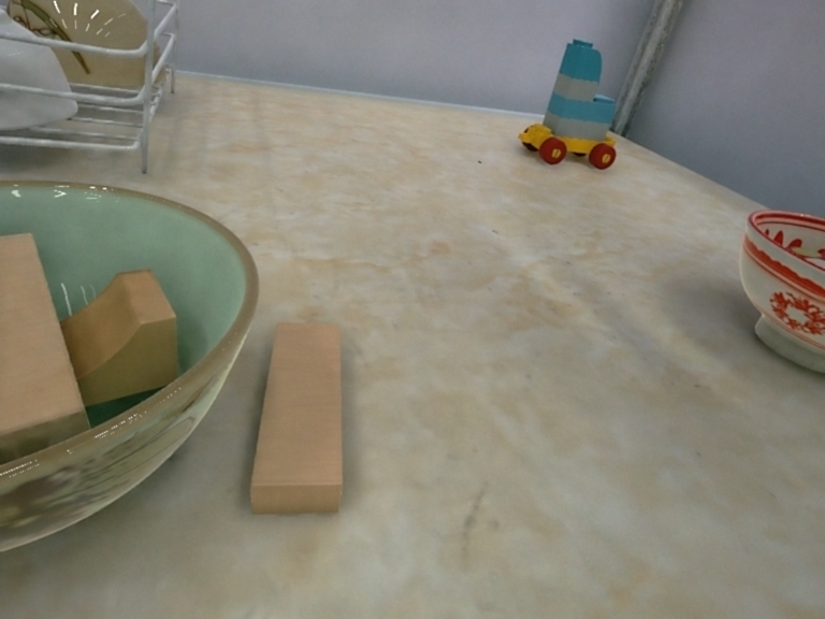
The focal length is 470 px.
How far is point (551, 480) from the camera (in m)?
0.168
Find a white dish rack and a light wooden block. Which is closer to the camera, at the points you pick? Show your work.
White dish rack: pixel (147, 116), depth ≈ 30.1 cm
Light wooden block: pixel (304, 364), depth ≈ 17.4 cm
Compare the depths: 17.4 < 30.1
Closer to the camera: light wooden block
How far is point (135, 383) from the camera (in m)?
0.133
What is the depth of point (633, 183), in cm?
51.6
